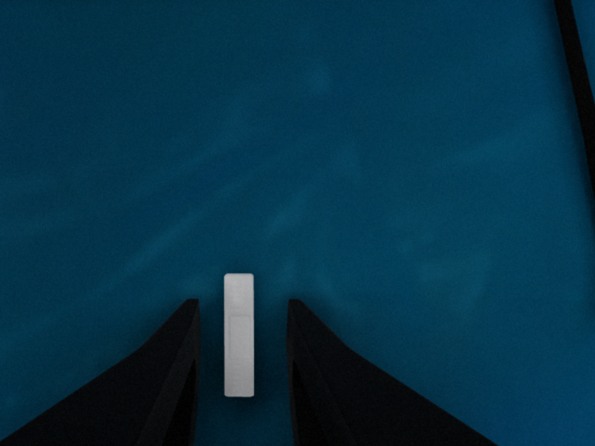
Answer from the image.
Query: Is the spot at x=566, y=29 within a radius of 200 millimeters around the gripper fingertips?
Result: Yep
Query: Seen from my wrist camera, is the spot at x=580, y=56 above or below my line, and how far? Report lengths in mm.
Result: Up by 57 millimeters
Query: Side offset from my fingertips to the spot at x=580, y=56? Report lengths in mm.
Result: Right by 82 millimeters
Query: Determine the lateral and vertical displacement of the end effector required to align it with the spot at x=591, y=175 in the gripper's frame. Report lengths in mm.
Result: Right by 85 millimeters / up by 31 millimeters
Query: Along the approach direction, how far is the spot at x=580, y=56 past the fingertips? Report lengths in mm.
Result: Roughly 29 millimeters
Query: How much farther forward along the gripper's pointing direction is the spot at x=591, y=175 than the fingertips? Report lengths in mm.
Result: Roughly 16 millimeters
